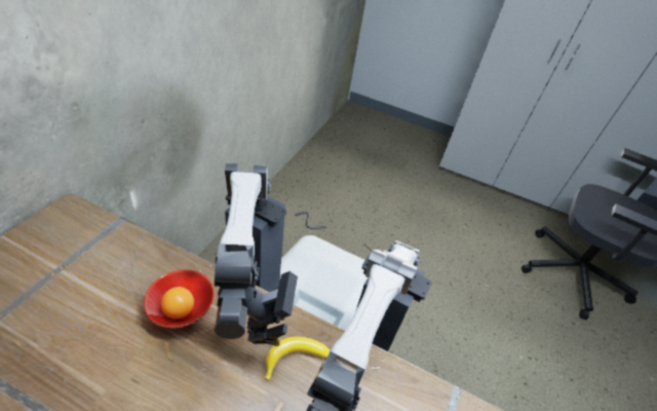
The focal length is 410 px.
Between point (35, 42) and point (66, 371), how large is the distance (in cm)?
79.5

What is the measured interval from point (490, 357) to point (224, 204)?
1582mm

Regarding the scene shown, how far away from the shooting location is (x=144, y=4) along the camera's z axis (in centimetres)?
127.5

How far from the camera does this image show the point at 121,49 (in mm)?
1264

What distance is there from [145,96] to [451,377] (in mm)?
1756

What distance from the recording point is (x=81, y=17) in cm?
110.7

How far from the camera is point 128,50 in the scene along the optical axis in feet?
4.233

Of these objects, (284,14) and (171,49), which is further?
(284,14)

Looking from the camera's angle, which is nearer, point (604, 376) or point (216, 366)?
point (216, 366)

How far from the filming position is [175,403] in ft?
2.913

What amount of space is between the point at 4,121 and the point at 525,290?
243.6 centimetres

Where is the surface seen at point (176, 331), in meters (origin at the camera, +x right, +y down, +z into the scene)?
(-0.373, 0.308, 1.005)

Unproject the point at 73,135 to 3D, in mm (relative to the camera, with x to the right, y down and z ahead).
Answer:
(-761, -210, 1226)

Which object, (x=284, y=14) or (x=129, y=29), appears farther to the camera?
(x=284, y=14)

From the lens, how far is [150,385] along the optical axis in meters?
0.907

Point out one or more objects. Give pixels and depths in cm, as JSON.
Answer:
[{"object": "yellow banana", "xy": [288, 347], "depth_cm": 97.9}, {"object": "orange ball", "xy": [180, 303], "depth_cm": 97.9}]

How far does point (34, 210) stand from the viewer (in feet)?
3.949

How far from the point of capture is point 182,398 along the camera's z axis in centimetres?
89.7
